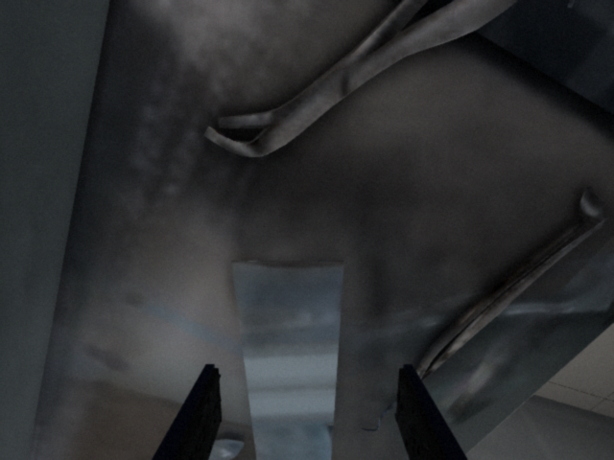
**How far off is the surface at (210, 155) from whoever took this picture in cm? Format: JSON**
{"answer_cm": 12.3}

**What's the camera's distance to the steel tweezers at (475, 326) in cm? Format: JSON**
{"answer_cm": 15.8}

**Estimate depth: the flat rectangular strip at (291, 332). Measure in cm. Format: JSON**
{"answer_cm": 16.4}

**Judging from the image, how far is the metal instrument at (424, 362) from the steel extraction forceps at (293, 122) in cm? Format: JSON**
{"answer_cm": 13.9}

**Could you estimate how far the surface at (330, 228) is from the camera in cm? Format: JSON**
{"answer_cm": 13.8}

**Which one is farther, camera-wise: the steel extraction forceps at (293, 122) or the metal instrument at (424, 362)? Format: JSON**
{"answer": "metal instrument"}

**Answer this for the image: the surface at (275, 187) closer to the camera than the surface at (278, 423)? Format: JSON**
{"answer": true}

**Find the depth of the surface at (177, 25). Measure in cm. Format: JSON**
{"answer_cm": 10.4}

